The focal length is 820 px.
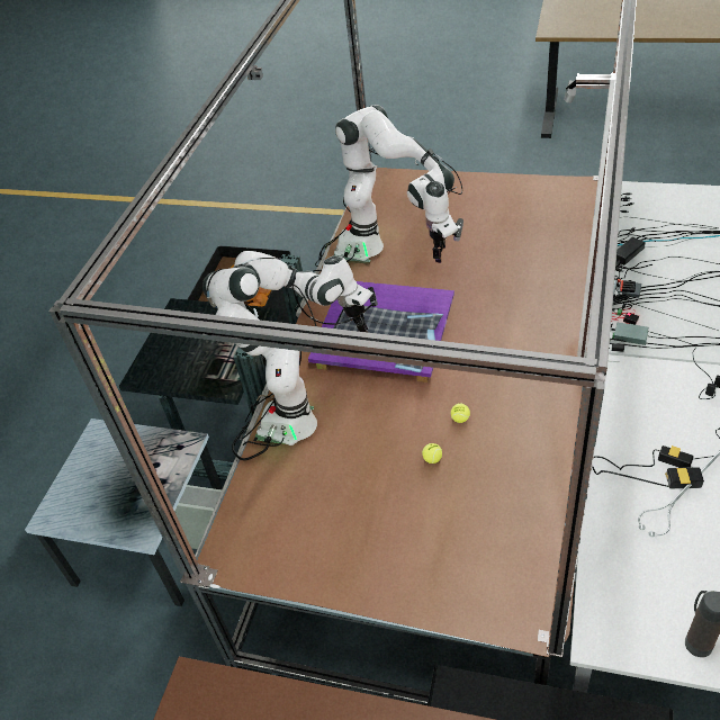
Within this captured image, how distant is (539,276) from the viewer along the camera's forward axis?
3492mm

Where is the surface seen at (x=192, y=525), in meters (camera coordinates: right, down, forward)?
(-0.703, 0.698, 3.465)

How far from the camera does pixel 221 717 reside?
7.611ft

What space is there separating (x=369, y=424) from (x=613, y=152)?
4.524ft

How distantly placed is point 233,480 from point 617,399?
1408mm

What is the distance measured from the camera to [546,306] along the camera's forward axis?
3.36 metres

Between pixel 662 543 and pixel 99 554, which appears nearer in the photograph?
pixel 662 543

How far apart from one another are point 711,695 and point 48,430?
3.22 metres

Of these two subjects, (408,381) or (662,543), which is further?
(408,381)

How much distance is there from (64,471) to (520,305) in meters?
2.00

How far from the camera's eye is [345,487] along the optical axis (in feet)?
9.28

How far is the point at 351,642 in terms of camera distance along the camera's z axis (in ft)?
10.62

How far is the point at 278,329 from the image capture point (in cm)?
169.3

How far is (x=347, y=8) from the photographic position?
3.60 m

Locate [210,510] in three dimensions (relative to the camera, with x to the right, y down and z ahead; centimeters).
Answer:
(-60.4, 60.9, 333.6)

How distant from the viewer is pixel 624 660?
91.31 inches

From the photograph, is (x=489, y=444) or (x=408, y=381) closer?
(x=489, y=444)
